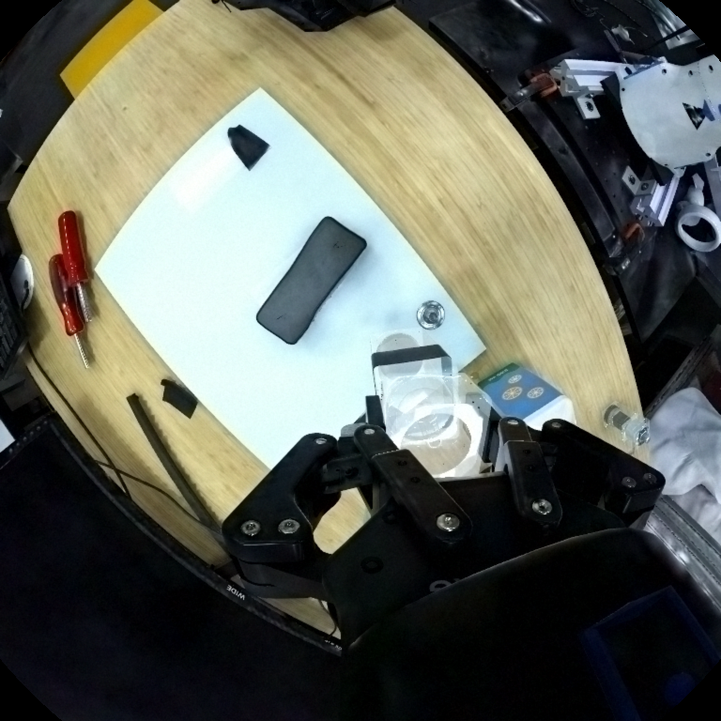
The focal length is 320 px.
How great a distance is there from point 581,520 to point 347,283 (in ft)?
0.967

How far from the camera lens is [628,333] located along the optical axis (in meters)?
1.098

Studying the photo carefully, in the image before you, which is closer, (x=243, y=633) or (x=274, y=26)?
(x=274, y=26)

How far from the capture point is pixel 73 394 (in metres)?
0.352

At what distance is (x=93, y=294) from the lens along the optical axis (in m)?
0.314

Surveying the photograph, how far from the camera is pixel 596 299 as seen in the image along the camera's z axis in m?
0.339

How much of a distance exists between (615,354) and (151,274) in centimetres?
61.6

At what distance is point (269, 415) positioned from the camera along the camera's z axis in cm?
36.3

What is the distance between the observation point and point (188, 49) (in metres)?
0.228

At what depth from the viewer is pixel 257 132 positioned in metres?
0.272

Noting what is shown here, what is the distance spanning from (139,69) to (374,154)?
35.7cm

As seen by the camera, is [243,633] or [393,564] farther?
[243,633]

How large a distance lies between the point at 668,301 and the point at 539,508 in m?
0.603

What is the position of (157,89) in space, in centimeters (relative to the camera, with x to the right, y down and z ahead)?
(-25.4, -33.8, 24.3)

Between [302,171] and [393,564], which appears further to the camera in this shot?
[302,171]

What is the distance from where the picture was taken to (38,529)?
0.194 meters

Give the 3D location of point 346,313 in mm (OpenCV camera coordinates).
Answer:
(-14, -49, 332)
